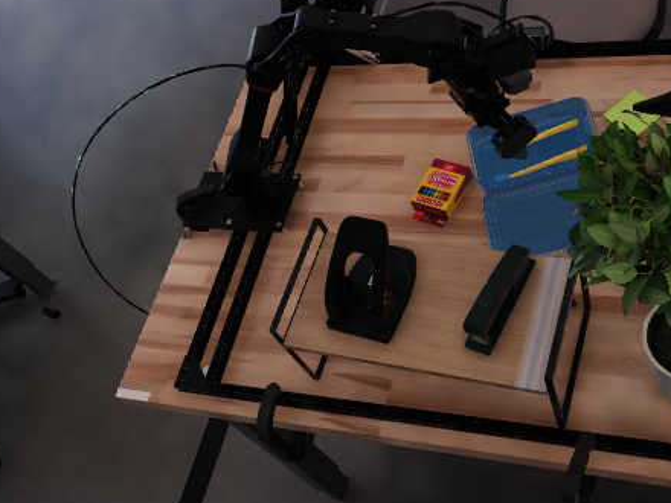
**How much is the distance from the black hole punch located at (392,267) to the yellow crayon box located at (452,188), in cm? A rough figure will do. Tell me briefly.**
About 27 cm apart.

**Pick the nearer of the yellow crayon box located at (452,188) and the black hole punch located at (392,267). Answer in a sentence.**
The nearer one is the black hole punch.

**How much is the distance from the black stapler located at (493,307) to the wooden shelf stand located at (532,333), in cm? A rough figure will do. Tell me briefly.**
Looks like 7 cm.

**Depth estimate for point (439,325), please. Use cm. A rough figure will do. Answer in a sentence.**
The camera is 107 cm from point (439,325).

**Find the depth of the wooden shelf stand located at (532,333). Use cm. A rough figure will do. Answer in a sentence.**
Its depth is about 102 cm.

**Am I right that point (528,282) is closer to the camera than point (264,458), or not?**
Yes

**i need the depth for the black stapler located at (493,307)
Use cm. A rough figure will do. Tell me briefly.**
100 cm.

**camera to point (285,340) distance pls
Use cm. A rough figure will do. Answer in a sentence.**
I'd say 114 cm.

